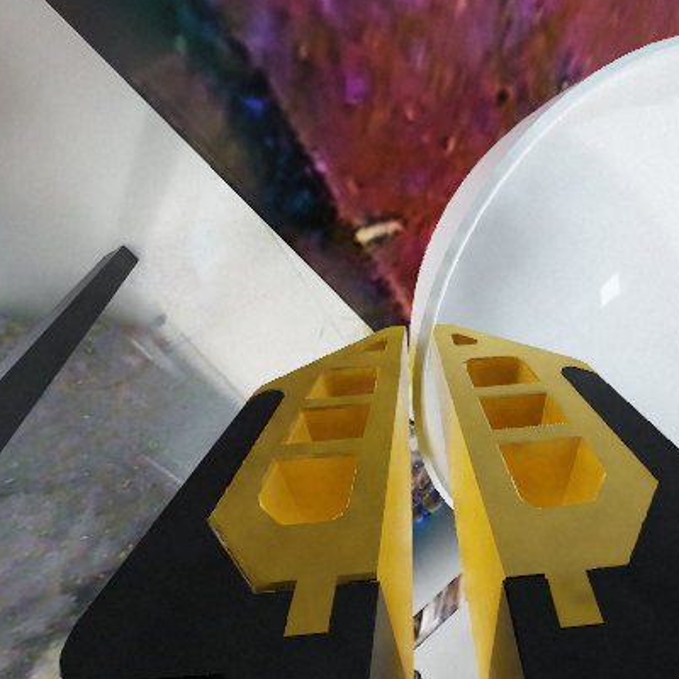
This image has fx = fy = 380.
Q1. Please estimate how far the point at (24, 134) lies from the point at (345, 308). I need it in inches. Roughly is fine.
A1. My estimate is 28 in.

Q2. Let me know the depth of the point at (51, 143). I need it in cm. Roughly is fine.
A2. Around 76 cm.

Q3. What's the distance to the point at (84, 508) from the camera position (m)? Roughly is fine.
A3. Close to 1.24 m.

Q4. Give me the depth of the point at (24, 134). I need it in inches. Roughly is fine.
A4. Depth: 29 in.

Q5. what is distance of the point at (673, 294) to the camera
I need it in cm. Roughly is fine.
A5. Maybe 12 cm.

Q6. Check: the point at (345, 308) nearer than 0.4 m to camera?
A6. No

